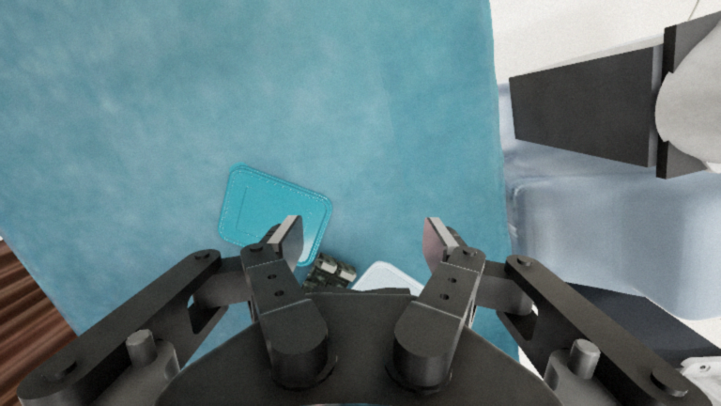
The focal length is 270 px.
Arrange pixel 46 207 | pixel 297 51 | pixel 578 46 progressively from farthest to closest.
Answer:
pixel 578 46, pixel 46 207, pixel 297 51

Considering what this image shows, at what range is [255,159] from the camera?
1.153ft

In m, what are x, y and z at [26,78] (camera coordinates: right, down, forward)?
(-0.404, -0.151, 0.328)

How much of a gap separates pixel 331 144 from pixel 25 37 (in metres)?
0.371

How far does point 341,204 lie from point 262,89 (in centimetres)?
17.0

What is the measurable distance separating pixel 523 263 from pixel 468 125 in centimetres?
26.8

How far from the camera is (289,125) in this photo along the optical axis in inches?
13.22

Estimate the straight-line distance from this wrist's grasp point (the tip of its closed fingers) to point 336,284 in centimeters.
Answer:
27.3

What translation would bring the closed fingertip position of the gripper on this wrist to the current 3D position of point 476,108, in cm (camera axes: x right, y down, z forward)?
(13.6, -12.8, 16.9)

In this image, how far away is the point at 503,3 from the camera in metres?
0.843

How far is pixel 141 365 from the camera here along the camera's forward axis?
6.5 cm

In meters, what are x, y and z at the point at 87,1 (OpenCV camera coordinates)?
(-0.301, -0.222, 0.299)

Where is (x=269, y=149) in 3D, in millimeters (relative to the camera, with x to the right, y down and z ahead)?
(-116, -68, 347)

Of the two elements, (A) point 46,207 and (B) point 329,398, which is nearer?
(B) point 329,398

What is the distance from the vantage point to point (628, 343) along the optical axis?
2.56 inches

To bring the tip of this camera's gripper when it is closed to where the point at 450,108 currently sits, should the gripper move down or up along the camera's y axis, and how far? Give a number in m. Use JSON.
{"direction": "up", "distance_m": 0.129}

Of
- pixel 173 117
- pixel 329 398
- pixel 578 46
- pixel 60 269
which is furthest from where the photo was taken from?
pixel 578 46

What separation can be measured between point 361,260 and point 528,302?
0.306 m

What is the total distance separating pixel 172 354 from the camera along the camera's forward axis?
6.9 cm

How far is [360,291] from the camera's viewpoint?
0.086m

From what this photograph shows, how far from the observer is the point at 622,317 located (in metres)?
0.546

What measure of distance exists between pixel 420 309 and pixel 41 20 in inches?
19.81

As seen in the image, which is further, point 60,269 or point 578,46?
point 578,46

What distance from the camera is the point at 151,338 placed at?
0.219 feet

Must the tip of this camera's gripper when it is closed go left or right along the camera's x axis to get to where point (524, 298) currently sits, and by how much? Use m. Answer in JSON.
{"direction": "right", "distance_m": 0.058}

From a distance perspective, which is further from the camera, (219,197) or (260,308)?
(219,197)

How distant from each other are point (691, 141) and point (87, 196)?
0.751 meters
